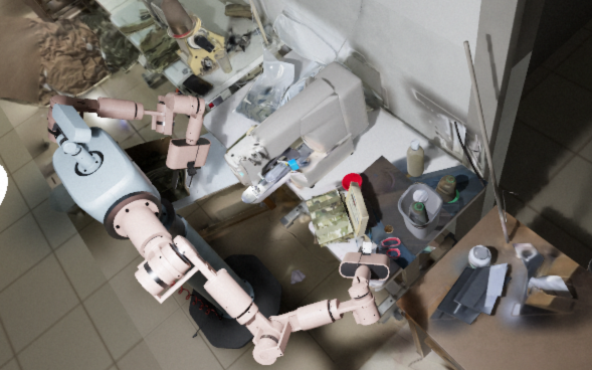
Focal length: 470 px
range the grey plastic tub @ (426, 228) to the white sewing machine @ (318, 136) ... 0.5 m
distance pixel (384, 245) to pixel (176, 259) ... 0.8 m
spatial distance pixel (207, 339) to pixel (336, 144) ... 1.2 m
